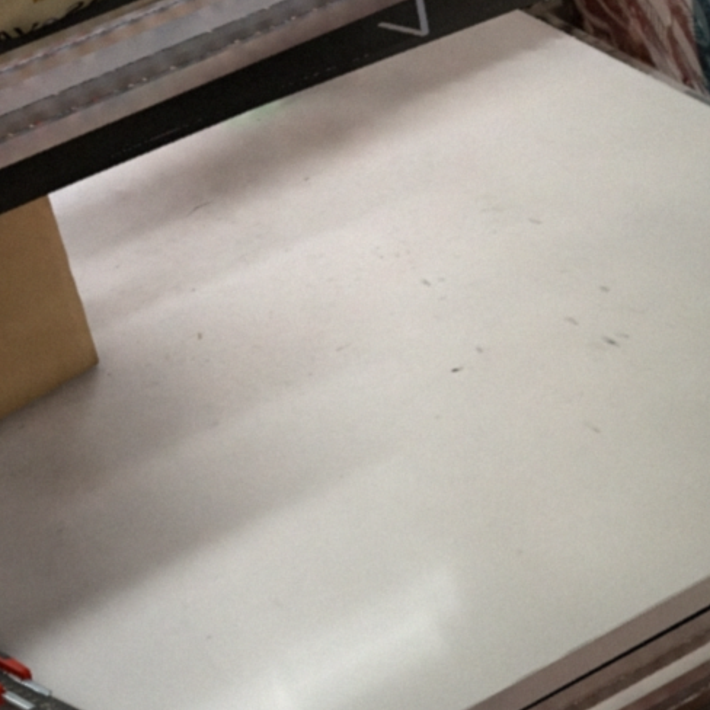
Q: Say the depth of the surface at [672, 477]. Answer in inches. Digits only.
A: 44.1
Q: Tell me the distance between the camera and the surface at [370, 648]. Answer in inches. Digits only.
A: 41.3
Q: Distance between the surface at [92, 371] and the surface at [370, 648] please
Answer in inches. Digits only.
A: 14.2
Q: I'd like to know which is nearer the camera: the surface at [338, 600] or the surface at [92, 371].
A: surface at [338, 600]
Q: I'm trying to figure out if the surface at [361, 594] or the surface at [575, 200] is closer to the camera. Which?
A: surface at [361, 594]
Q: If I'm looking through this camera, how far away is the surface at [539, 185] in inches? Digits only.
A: 55.8
